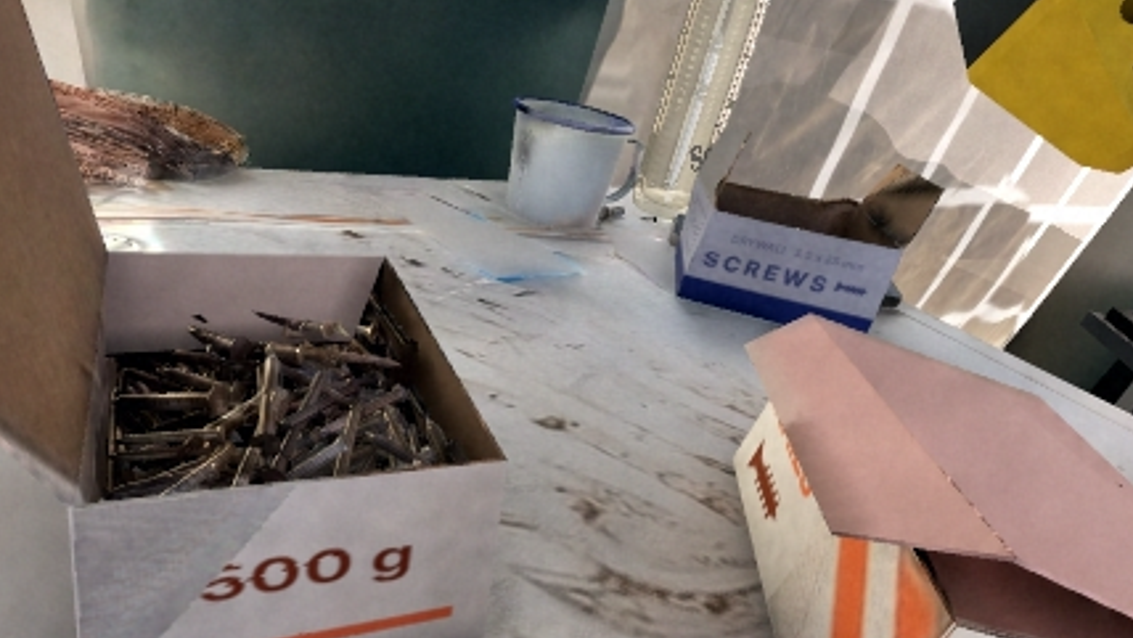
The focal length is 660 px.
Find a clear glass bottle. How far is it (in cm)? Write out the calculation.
Pixel: (726, 9)
Edges: (677, 34), (751, 60)
Apparent size = √((751 - 677)² + (60 - 34)²) = 78 px
Physical size ≈ 5.9 cm
Depth = focal length × physical size / apparent size = 660 × 5.9 / 78 = 49.9 cm
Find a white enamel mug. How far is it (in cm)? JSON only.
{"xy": [551, 146], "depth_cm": 45.0}
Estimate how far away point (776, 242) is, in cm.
38.1
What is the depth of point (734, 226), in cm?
38.2
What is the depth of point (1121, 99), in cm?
13.5
